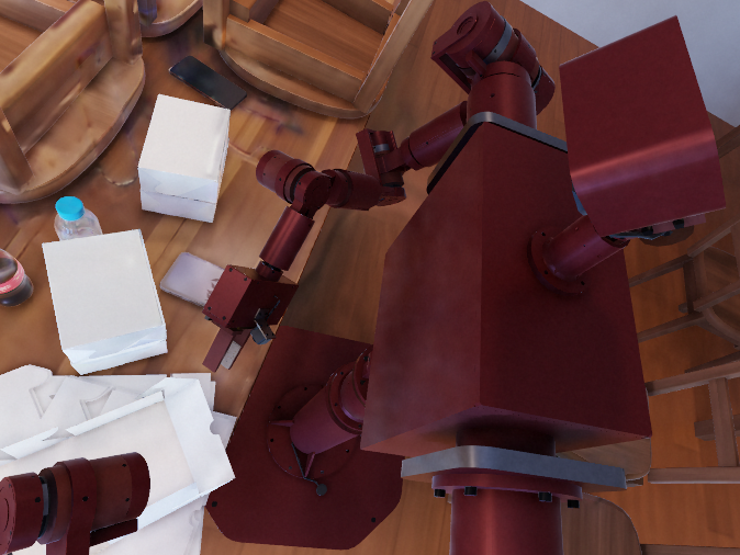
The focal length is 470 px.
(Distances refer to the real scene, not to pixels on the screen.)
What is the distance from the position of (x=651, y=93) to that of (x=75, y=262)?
73.8 cm

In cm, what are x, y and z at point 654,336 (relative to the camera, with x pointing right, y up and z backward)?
(128.3, -25.9, -199.5)

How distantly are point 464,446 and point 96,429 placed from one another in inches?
24.55

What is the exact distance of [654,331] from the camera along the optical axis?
6.501ft

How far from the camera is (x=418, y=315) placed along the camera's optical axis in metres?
0.507

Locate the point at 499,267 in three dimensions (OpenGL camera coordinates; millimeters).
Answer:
(113, 10, -393)

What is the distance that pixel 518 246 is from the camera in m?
0.410

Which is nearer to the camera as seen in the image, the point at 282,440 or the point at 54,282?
the point at 54,282

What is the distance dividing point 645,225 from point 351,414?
0.716 m

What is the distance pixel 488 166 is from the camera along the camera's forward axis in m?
0.440

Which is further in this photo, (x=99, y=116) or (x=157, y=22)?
(x=157, y=22)

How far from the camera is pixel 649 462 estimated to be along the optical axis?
4.476 feet

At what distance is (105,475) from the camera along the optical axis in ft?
1.470

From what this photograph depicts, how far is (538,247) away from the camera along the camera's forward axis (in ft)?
1.335

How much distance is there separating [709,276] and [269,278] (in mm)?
1942

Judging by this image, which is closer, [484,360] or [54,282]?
[484,360]

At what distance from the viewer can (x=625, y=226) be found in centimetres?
27.2
